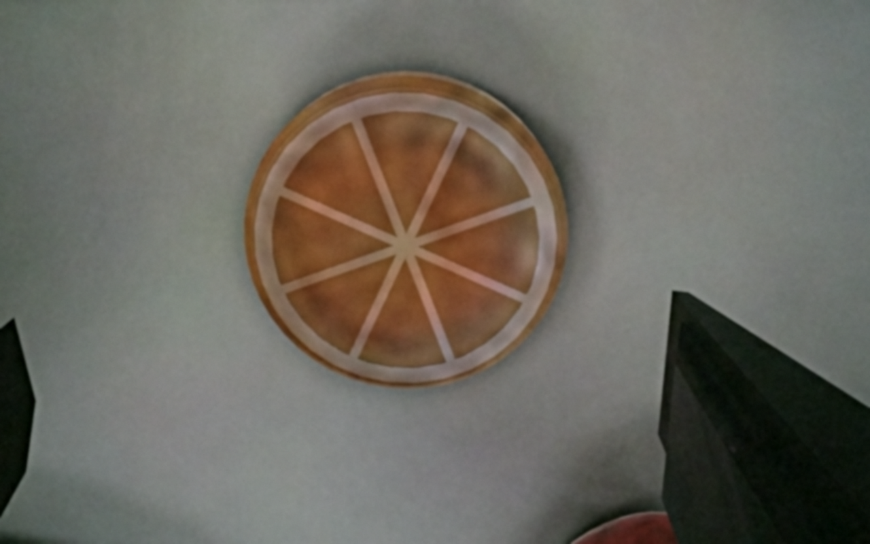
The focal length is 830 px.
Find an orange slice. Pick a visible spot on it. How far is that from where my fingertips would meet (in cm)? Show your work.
Where the fingertips would meet: at (354, 343), depth: about 11.0 cm
Orange slice: at (357, 198), depth: about 13.9 cm
Ahead = object depth - fingertip depth = 13.9 - 11.0 = 2.9 cm
Right of the fingertips: about -0.2 cm
Down from the fingertips: about -2.2 cm
Total distance = sqrt(ahead^2 + right^2 + down^2) = sqrt(2.9^2 + (-0.2)^2 + (-2.2)^2) = 3.6 cm
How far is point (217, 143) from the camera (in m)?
0.16
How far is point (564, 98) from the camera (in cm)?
15.4
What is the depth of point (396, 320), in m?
0.15
